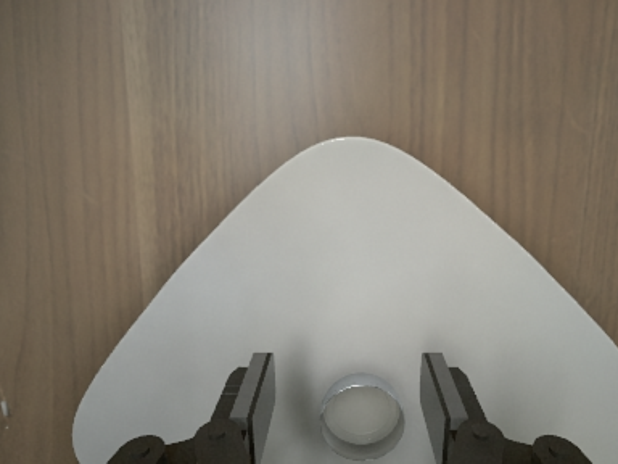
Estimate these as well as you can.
**Question:** The round lid located at (348, 411): more than 0.4 meters from the lens or not? Format: JSON
**Answer:** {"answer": false}

**Question:** Would point (200, 10) be more than 0.1 meters from the camera in this shot? Format: JSON
**Answer:** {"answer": true}

**Question:** What is the true 3D distance from point (55, 197) to the round lid located at (348, 411) (m)? No need to be exact. Format: JSON
**Answer:** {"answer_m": 0.17}

